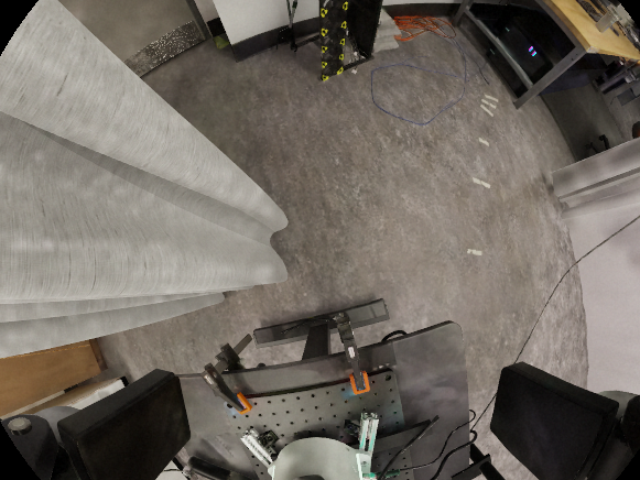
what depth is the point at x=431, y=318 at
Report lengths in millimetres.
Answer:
1172
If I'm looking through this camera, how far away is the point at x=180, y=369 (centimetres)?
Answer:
116.6
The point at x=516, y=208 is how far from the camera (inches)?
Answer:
47.6
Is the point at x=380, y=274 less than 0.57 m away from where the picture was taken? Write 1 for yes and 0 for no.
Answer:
0
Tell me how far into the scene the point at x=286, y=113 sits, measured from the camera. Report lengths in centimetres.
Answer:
126.1
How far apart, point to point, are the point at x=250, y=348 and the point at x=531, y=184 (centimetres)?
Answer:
189.3
